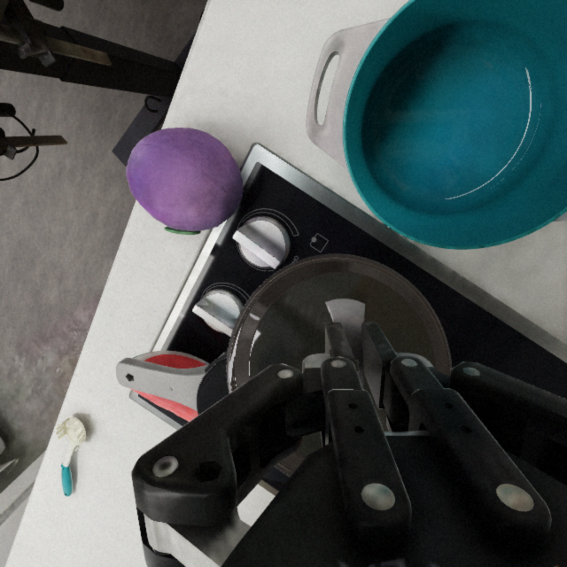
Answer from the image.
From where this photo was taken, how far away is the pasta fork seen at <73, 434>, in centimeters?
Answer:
45.1 cm
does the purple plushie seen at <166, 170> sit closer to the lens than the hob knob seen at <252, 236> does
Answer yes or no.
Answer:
yes
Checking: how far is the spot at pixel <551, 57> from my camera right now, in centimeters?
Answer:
18.9 cm
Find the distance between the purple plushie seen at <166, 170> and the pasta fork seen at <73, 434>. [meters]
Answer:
0.390 m
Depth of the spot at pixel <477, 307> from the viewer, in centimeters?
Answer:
26.3 cm
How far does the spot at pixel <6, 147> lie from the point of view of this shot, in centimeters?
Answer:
57.0 cm
